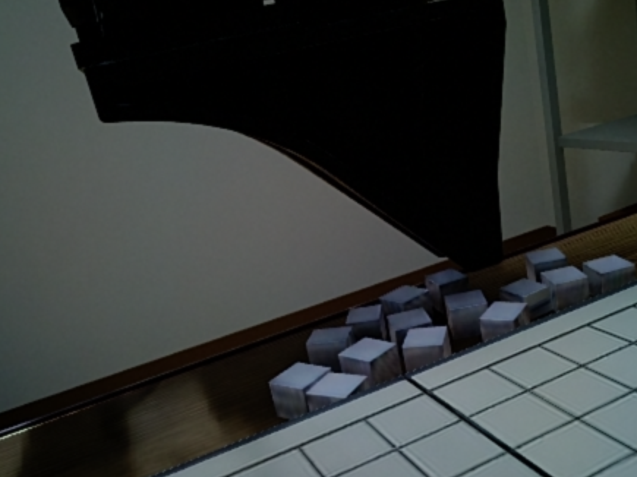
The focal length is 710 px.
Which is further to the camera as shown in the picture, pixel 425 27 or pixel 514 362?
pixel 425 27

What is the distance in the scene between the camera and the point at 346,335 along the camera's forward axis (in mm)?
196

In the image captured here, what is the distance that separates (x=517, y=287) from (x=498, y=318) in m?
0.03

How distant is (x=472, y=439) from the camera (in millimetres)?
123

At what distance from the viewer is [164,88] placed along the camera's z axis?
0.569 ft

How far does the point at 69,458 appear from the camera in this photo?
183mm

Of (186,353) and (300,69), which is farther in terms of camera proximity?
(186,353)

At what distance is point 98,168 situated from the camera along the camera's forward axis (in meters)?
1.95

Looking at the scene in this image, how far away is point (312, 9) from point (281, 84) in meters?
0.02

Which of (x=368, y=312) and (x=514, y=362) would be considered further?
(x=368, y=312)

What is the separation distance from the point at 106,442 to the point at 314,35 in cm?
11.5

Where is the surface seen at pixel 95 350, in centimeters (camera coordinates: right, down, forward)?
(-61.9, 31.4, 202.9)

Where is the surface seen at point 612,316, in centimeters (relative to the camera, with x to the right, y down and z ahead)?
(6.8, 1.8, 15.7)

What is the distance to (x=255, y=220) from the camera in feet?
7.01

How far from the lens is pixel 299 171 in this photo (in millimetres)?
2164

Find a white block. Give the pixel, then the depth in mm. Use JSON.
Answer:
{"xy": [295, 397], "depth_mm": 172}

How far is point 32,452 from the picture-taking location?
0.625 feet

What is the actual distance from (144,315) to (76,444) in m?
1.93
